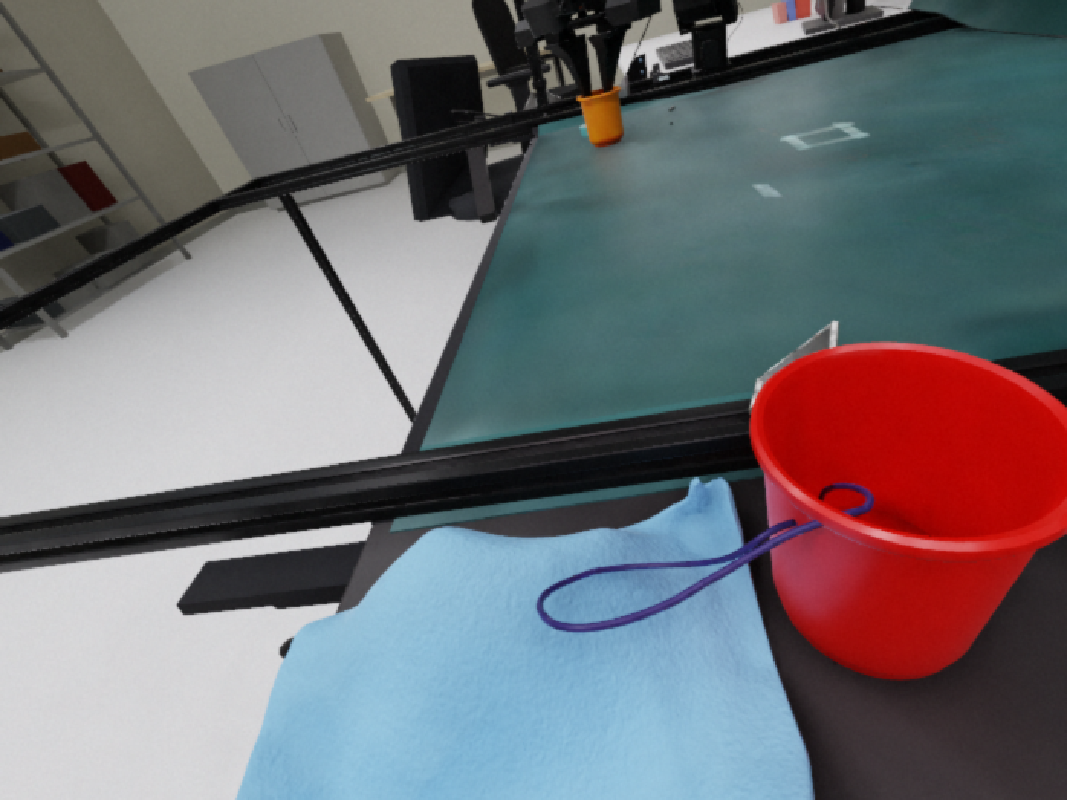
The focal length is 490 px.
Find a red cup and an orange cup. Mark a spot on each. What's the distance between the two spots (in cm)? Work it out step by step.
Red cup: pixel (998, 455), depth ≈ 11.7 cm
Orange cup: pixel (598, 121), depth ≈ 64.8 cm
Difference across the image ≈ 36.5 cm
Depth difference = 64.8 - 11.7 = 53.1 cm
Total distance = √(difference across the image² + depth difference²) = √(36.5² + 53.1²) = 64.4 cm
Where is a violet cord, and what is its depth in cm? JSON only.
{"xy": [743, 557], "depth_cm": 9.7}
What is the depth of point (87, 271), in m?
0.720
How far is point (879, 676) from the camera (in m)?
0.128
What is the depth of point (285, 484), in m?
0.217
